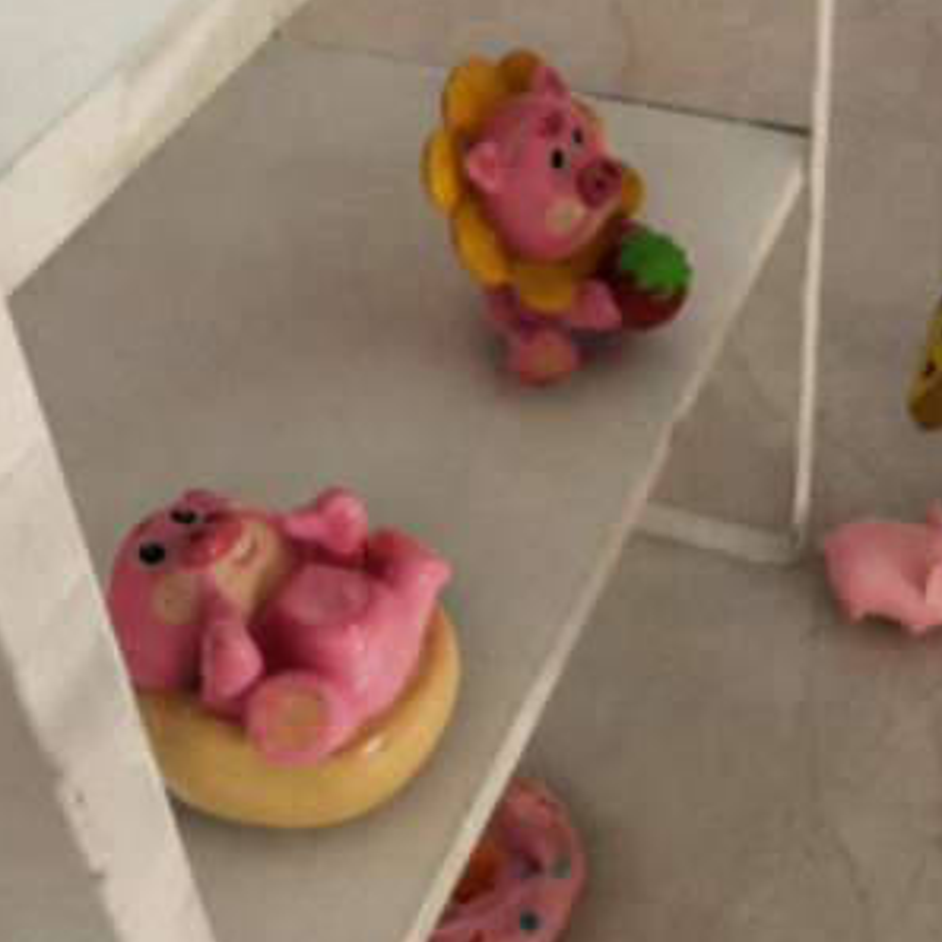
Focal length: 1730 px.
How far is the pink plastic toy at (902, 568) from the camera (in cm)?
51.6
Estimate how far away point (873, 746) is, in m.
0.493
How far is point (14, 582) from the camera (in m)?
0.148
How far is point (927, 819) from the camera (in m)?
0.474
